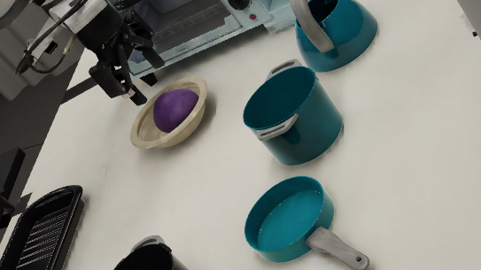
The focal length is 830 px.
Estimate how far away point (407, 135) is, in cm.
101.1
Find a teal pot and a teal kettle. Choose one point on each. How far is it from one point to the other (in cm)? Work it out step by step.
Teal pot: at (288, 131), depth ≈ 105.6 cm
Teal kettle: at (329, 33), depth ≈ 118.0 cm
Difference in the image plane ≈ 15.7 cm
Depth difference = 118.0 − 105.6 = 12.4 cm
Distance = √(difference in the image plane² + depth difference²) = √(15.7² + 12.4²) = 20.0 cm
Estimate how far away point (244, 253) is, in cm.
104.6
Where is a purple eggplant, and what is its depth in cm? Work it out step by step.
Position in the image: (171, 103)
Edges: (155, 124), (190, 89)
Size in the image = √((190 − 155)² + (124 − 89)²) = 49 px
Actual size ≈ 8.3 cm
Depth = focal length × actual size ÷ size in the image = 830 × 8.3 ÷ 49 = 140.6 cm
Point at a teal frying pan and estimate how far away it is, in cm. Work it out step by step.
Position in the image: (277, 214)
Edges: (267, 260), (333, 219)
Size in the image = √((333 − 267)² + (260 − 219)²) = 78 px
Actual size ≈ 9.3 cm
Depth = focal length × actual size ÷ size in the image = 830 × 9.3 ÷ 78 = 99.0 cm
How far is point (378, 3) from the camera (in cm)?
126.3
